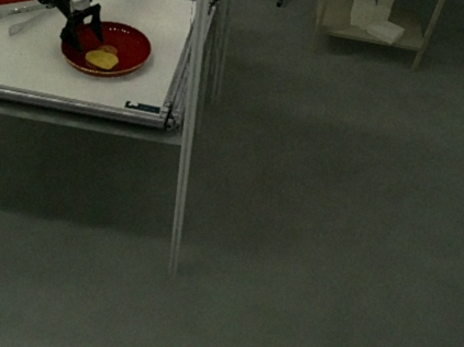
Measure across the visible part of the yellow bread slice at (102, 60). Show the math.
Physical size: about 10.6 cm
Opposite edges: (85, 60), (118, 60)
Size in the image = 118 - 85 = 33 px
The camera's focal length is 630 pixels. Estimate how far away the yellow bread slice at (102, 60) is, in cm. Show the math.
Depth = focal length * physical size / size in the image = 630 * 10.6 / 33 = 202.4 cm
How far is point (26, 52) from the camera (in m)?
2.097
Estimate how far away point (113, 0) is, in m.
2.385
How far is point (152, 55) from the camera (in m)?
2.171
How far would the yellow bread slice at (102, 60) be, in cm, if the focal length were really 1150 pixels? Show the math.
Depth = focal length * physical size / size in the image = 1150 * 10.6 / 33 = 369.4 cm
